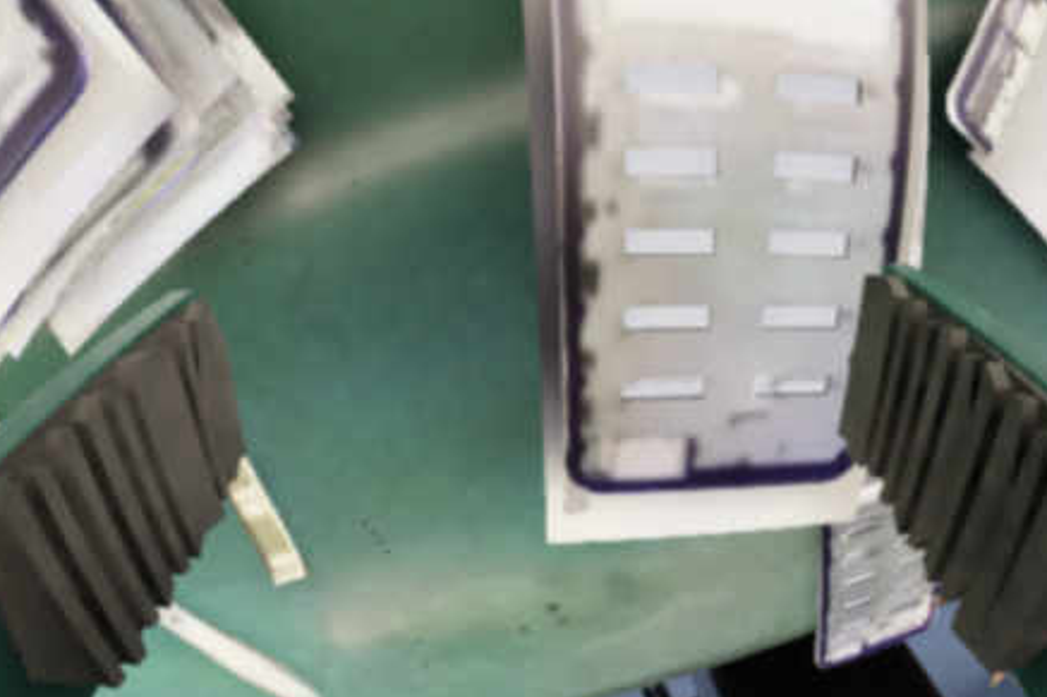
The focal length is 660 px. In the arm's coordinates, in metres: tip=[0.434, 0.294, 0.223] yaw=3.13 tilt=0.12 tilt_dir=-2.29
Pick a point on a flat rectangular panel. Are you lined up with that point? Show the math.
Flat rectangular panel: pixel (712, 39)
Where the gripper would land: (505, 209)
Offset right in the picture ≈ 0.038 m
Offset up in the picture ≈ 0.045 m
Picture right, in the arm's axes = (cos(yaw), sin(yaw)) = (cos(3.13), sin(3.13)) = (-1.000, 0.012)
Picture up, in the arm's axes = (-sin(yaw), cos(yaw)) = (-0.012, -1.000)
Move = offset right * picture right + offset up * picture up = 0.038 * (-1.000, 0.012) + 0.045 * (-0.012, -1.000) = (-0.039, -0.045) m
Target = tip + move = (0.434, 0.294) + (-0.039, -0.045) = (0.395, 0.249) m
Distance to move = sqrt((-0.039)^2 + (-0.045)^2) = 0.060 m
Lined up (within 0.02 m)? 0.060 >= 0.02, so no
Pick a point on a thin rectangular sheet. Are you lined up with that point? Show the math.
Thin rectangular sheet: pixel (825, 504)
Where the gripper would land: (505, 209)
Offset right in the picture ≈ 0.080 m
Offset up in the picture ≈ -0.068 m
Picture right, in the arm's axes = (cos(yaw), sin(yaw)) = (cos(3.13), sin(3.13)) = (-1.000, 0.012)
Picture up, in the arm's axes = (-sin(yaw), cos(yaw)) = (-0.012, -1.000)
Move = offset right * picture right + offset up * picture up = 0.080 * (-1.000, 0.012) + (-0.068) * (-0.012, -1.000) = (-0.079, 0.069) m
Target = tip + move = (0.434, 0.294) + (-0.079, 0.069) = (0.355, 0.363) m
Distance to move = sqrt((-0.079)^2 + 0.069^2) = 0.105 m
Lined up (within 0.02 m)? 0.105 >= 0.02, so no
